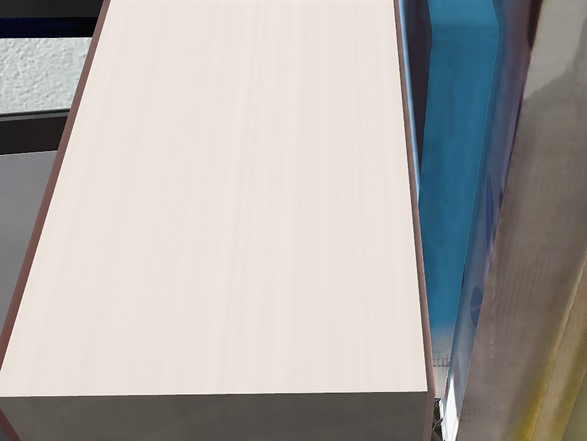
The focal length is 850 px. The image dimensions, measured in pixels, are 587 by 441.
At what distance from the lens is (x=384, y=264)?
0.152 feet

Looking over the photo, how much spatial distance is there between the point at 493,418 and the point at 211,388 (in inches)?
9.60

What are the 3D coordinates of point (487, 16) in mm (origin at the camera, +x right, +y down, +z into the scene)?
(44, -46, 191)

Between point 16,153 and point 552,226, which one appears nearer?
point 552,226

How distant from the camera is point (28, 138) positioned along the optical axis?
0.513m

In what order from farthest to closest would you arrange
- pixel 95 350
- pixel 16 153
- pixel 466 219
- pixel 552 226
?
pixel 16 153 → pixel 466 219 → pixel 552 226 → pixel 95 350

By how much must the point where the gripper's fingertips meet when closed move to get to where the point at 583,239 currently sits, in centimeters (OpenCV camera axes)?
(6.8, -2.5, 9.1)

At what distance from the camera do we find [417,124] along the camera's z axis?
0.736 feet

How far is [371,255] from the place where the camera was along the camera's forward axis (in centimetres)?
4.7

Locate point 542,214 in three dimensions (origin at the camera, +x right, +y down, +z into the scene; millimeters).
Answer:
(58, -1, 198)

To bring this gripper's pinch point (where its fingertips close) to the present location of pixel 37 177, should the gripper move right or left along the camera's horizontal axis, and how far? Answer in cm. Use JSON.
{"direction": "left", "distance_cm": 16.3}

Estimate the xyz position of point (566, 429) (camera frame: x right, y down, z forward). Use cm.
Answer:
(9.2, 7.0, 28.5)

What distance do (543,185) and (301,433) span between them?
0.158 meters

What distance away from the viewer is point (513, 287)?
0.219 metres

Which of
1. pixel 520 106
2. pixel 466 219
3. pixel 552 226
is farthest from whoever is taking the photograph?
pixel 466 219

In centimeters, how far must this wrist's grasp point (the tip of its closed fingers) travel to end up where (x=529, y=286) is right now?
12.1

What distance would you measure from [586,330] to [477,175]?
5.2 centimetres

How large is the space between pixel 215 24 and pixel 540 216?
0.497 ft

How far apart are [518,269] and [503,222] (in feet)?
0.062

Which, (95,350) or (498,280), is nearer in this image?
(95,350)

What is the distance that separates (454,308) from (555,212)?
7.2 cm

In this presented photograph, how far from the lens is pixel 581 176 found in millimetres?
189

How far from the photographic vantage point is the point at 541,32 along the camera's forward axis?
0.527 ft

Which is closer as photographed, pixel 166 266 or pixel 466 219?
pixel 166 266

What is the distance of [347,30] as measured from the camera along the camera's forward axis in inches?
2.39

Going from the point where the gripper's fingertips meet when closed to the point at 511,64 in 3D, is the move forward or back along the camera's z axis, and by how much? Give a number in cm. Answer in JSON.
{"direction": "forward", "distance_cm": 7.0}

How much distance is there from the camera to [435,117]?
0.206 m
